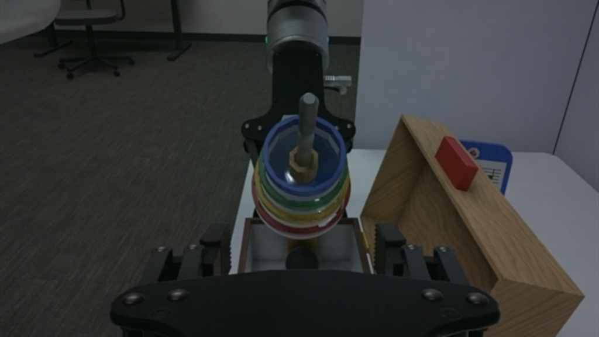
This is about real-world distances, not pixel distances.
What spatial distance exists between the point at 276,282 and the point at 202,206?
203.5cm

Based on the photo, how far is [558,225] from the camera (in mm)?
688

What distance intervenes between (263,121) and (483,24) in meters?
0.629

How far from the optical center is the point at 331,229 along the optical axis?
41.8 cm

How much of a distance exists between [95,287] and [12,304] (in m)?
0.258

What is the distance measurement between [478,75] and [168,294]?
87.4 cm

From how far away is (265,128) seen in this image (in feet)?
1.189

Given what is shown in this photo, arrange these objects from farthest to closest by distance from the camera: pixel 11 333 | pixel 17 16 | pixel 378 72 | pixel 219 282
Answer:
pixel 11 333 > pixel 378 72 > pixel 17 16 > pixel 219 282

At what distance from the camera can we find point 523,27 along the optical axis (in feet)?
2.725

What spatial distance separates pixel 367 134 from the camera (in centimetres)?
93.8

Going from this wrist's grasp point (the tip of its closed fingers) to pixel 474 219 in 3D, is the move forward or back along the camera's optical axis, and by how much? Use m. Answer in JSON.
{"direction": "forward", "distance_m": 0.060}

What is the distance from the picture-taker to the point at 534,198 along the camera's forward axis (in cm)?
75.7

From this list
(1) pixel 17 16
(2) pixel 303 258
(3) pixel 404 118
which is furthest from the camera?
(2) pixel 303 258

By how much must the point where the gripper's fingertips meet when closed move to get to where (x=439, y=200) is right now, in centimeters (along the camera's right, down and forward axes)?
(10.5, -0.7, 17.3)

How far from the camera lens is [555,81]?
873 mm

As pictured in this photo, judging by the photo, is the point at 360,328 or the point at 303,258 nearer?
the point at 360,328

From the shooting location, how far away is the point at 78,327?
1456mm

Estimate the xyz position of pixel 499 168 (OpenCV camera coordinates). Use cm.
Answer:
(23.1, 0.0, 53.1)

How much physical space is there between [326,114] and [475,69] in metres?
0.605

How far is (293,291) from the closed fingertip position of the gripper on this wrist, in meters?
0.064

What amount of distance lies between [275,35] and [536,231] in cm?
50.3

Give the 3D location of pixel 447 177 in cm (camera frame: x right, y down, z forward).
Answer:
(8.9, 0.5, 27.8)

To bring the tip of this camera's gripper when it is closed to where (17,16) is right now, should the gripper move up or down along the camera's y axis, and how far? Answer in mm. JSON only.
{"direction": "up", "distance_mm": 126}

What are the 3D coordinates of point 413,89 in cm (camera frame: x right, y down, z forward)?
(22.2, -15.3, 89.1)

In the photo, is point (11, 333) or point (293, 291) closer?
point (293, 291)

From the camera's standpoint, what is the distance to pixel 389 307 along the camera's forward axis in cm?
10.5

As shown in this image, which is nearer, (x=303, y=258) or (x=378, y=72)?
(x=303, y=258)
